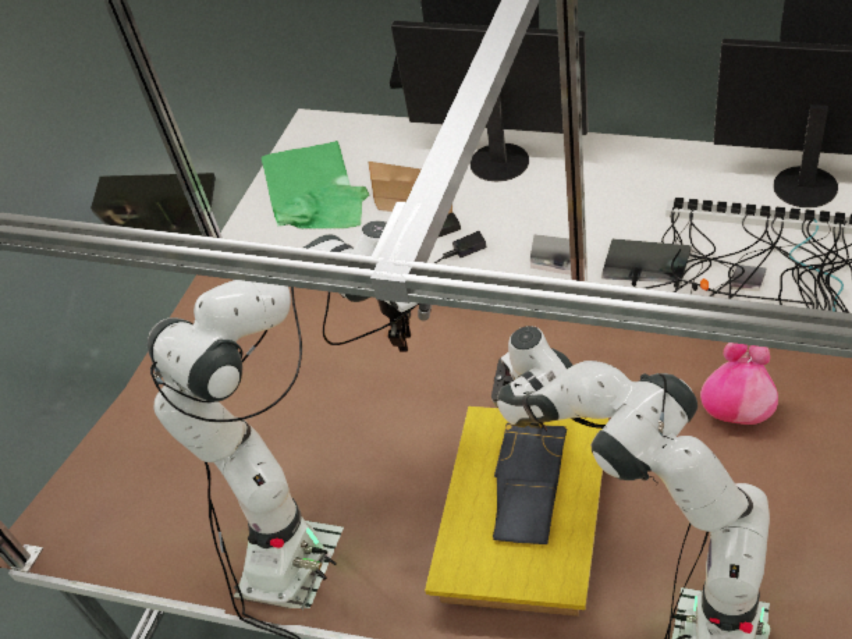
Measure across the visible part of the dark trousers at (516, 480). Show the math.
True size ≈ 15.5 cm
Opposite edges: (494, 477), (556, 487)
Size in pixels = √((556 - 494)² + (487 - 477)²) = 63 px
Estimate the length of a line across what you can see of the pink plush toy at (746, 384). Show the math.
True size ≈ 17.4 cm
Opposite edges: (707, 379), (776, 388)
Size in pixels = √((776 - 707)² + (388 - 379)²) = 70 px
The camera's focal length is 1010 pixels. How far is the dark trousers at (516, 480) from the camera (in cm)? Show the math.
Depth = focal length × true size / size in pixels = 1010 × 15.5 / 63 = 248.5 cm
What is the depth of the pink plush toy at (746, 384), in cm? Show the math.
Depth = focal length × true size / size in pixels = 1010 × 17.4 / 70 = 251.1 cm
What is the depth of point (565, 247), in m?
3.036
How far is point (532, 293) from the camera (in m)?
1.298
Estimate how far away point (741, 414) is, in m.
2.523
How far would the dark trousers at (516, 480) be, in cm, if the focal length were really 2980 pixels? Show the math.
Depth = focal length × true size / size in pixels = 2980 × 15.5 / 63 = 733.2 cm
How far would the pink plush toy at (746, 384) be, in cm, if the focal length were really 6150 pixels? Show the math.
Depth = focal length × true size / size in pixels = 6150 × 17.4 / 70 = 1528.7 cm
